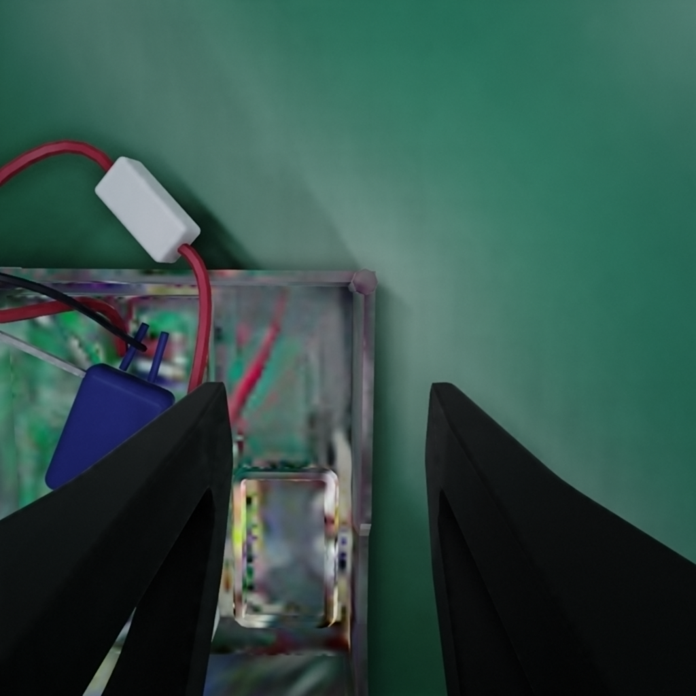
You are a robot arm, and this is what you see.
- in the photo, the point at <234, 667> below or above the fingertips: below
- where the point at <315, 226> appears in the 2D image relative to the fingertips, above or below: above
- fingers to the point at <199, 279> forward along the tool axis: 1 inch
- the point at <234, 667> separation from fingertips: 3 inches
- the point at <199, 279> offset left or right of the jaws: 1 inch to the left
